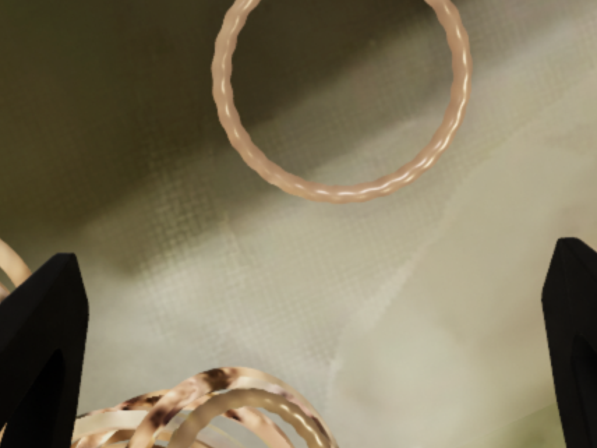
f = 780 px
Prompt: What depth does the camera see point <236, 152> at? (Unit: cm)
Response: That's 17.9 centimetres.

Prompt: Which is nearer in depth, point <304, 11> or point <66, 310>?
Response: Closer: point <66, 310>

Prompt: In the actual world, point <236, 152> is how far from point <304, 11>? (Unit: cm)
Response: 3.5 centimetres or so.

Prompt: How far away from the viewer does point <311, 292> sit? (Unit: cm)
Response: I'd estimate 18.9 centimetres.

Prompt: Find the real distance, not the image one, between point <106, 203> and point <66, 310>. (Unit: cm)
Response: Roughly 6.8 centimetres in a straight line.

